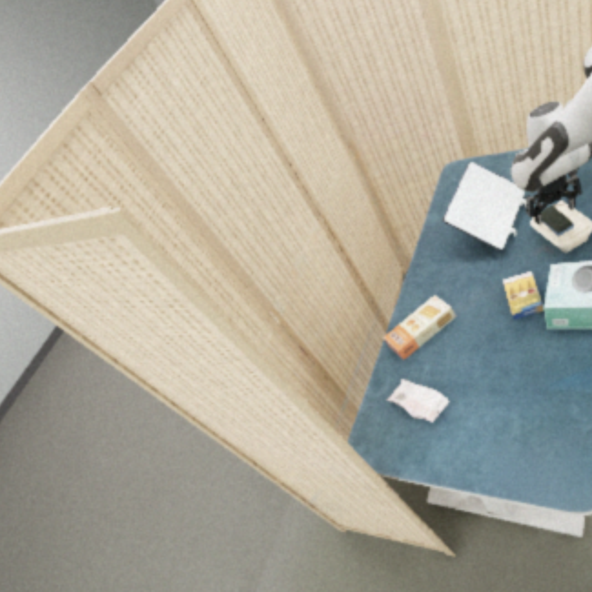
The segment joining the egg roll box at (396, 337) and the speaker box at (587, 299) has a length of 55cm.
The spot at (314, 303) is at a depth of 194cm.
The distance between the lens and the egg roll box at (396, 337) is 151cm.
In camera coordinates, the spot at (354, 330) has a depth of 218cm.
